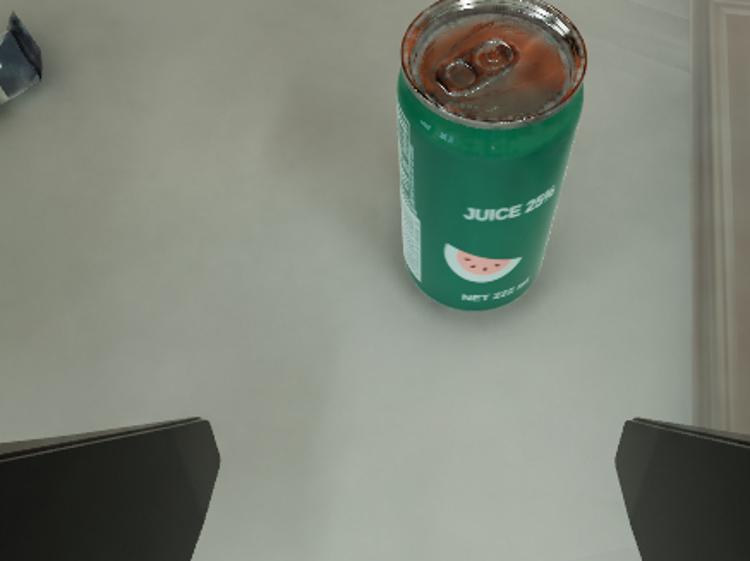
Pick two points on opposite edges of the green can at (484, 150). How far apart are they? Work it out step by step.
Real size ≈ 5.3 cm
Opposite edges: (398, 143), (569, 158)
Size in the image = √((569 − 398)² + (158 − 143)²) = 172 px
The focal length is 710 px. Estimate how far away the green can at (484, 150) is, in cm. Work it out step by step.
Distance = focal length × real size ÷ size in the image = 710 × 5.3 ÷ 172 = 21.9 cm
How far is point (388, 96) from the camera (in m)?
0.34
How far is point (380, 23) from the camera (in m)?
0.36
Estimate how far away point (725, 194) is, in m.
0.31
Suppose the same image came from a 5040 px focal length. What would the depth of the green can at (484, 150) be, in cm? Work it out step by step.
Distance = focal length × real size ÷ size in the image = 5040 × 5.3 ÷ 172 = 155.3 cm
